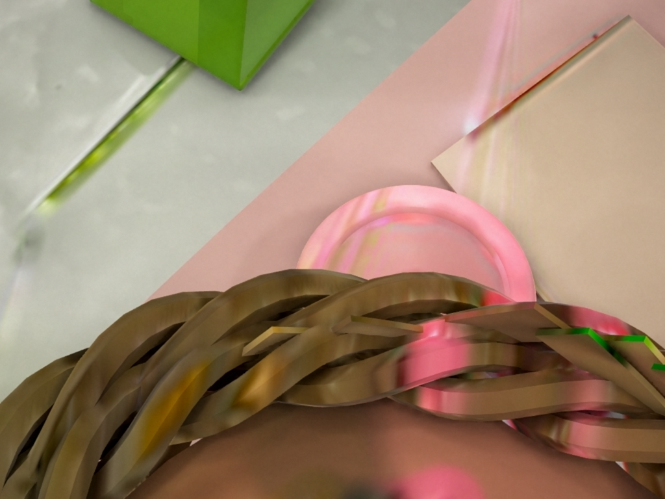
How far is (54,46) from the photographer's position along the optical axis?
0.335m

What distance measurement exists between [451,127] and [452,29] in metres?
0.036

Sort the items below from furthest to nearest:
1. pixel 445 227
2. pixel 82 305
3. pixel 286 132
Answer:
1. pixel 286 132
2. pixel 82 305
3. pixel 445 227

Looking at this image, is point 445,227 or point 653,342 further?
point 445,227

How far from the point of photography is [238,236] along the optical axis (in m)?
0.310

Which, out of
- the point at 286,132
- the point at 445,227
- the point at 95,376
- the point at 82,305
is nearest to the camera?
the point at 95,376

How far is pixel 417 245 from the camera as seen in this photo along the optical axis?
0.280 metres

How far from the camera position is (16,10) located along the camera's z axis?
0.340 m

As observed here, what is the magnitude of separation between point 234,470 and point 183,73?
0.192 m

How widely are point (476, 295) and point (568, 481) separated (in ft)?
0.107

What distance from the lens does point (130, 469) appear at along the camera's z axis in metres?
0.155

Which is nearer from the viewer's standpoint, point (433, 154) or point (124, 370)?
point (124, 370)

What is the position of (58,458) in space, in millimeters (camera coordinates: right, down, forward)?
(-40, 30, 151)

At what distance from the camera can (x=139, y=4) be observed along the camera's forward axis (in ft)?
1.065

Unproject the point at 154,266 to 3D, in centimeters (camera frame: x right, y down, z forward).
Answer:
(-5.3, 0.5, 30.7)

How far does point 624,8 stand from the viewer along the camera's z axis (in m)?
0.341

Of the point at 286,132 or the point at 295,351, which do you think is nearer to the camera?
the point at 295,351

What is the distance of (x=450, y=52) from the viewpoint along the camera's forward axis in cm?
33.4

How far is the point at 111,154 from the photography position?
32.1cm

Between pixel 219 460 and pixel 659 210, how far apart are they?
0.618ft

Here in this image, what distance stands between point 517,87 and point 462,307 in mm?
176

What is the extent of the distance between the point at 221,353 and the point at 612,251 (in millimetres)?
177

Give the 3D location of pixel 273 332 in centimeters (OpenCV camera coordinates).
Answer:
(-0.9, 1.3, 15.7)
